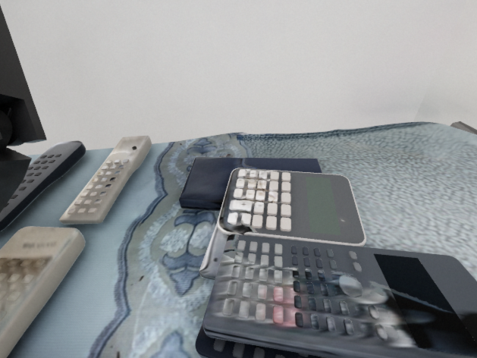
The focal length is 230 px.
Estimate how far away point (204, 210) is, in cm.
23.9
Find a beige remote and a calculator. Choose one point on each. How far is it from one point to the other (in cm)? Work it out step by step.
Beige remote: at (14, 295), depth ≈ 15.6 cm
Calculator: at (278, 211), depth ≈ 20.3 cm
Gap in the image plane ≈ 19.2 cm
Depth gap = 20.3 - 15.6 = 4.7 cm
Straight-line distance = √(gap in the image plane² + depth gap²) = √(19.2² + 4.7²) = 19.8 cm
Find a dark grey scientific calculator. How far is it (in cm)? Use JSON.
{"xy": [293, 280], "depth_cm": 14.8}
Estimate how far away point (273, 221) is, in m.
0.192
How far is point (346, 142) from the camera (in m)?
0.326
